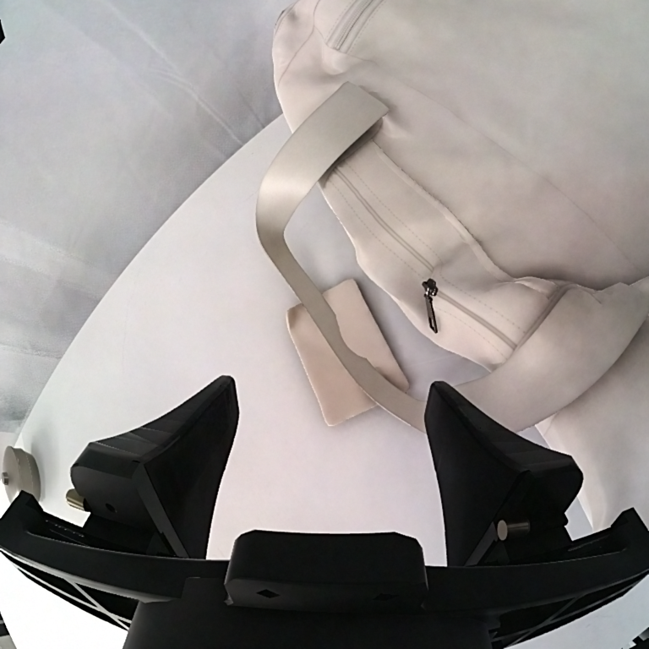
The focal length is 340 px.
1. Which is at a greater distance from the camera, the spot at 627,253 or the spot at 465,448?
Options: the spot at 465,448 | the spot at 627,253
the spot at 627,253
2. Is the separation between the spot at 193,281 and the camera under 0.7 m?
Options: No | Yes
Yes
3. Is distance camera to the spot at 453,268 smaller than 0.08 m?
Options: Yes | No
No
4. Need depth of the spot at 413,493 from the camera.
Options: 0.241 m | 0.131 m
0.241 m
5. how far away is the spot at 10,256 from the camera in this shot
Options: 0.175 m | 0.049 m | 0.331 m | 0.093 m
0.331 m
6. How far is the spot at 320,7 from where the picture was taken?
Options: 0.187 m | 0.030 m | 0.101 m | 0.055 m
0.187 m
